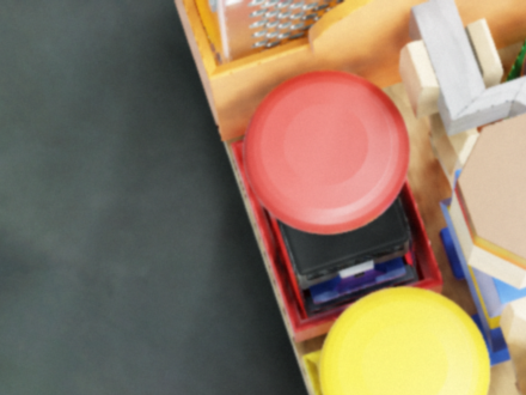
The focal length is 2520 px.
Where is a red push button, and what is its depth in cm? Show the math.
Location: (328, 183)
Edge pixels: (266, 208), (409, 161)
Size in pixels = √((409 - 266)² + (208 - 161)²) = 151 px
True size ≈ 3.6 cm
Depth = focal length · true size / size in pixels = 2520 · 3.6 / 151 = 60.1 cm
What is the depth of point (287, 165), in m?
0.594
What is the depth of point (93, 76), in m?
0.695
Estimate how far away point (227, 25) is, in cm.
57.3
